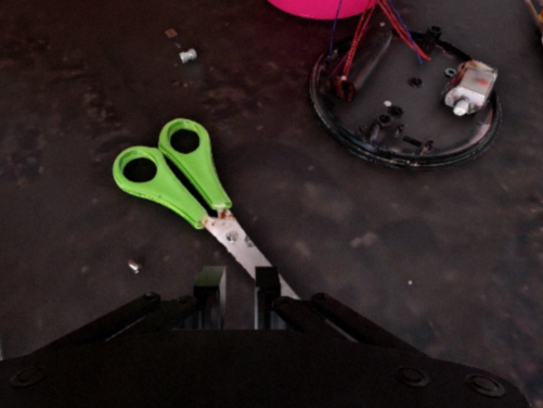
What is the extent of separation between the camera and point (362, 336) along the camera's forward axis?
71 millimetres

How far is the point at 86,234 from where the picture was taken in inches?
6.11

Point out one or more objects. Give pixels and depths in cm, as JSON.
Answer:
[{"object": "black clock back cover", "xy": [384, 71], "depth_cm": 21.1}, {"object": "green scissors", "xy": [199, 173], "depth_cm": 16.6}]

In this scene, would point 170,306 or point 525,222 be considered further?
point 525,222

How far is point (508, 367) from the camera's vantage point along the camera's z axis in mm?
138

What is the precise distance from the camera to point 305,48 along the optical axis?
0.735ft

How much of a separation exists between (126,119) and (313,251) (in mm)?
136

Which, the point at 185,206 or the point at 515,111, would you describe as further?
the point at 515,111

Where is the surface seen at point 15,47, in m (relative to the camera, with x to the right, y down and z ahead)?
(-0.183, -0.112, 0.215)

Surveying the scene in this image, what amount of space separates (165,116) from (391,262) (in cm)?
15.1

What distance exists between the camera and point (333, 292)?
148 mm

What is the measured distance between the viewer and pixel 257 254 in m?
0.149

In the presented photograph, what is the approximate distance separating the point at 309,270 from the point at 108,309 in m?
0.092

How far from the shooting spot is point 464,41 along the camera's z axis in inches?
9.14

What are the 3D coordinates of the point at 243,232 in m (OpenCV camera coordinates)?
(-0.014, 0.014, 0.153)

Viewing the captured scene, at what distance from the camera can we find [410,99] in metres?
0.200

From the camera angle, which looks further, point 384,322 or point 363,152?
point 363,152

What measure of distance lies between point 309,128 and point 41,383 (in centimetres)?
17.0
